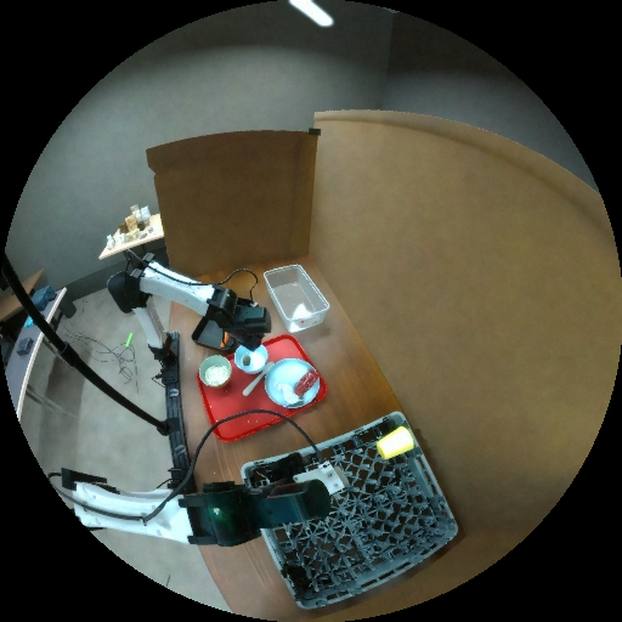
What distance separates the clear plastic bin at (x=283, y=284) from the point at (x=422, y=487)?
approximately 103.3 centimetres

What's the distance from my viewpoint to the point at (x=379, y=265)?
approximately 66.0 centimetres

Give me the direct distance from the light blue bowl at (x=256, y=358) to the yellow cup at (x=396, y=439).
approximately 54.3 centimetres

Looking at this photo, what's the depth of the light blue plate at (x=287, y=368)?
approximately 74.9 centimetres

